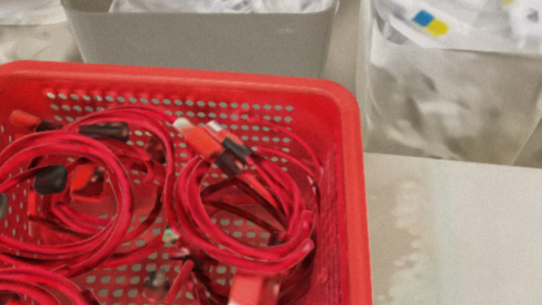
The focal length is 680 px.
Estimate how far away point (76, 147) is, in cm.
26.4
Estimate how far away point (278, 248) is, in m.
0.260
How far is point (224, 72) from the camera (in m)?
0.299
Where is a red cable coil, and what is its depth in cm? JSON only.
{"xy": [196, 136], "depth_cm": 27.3}
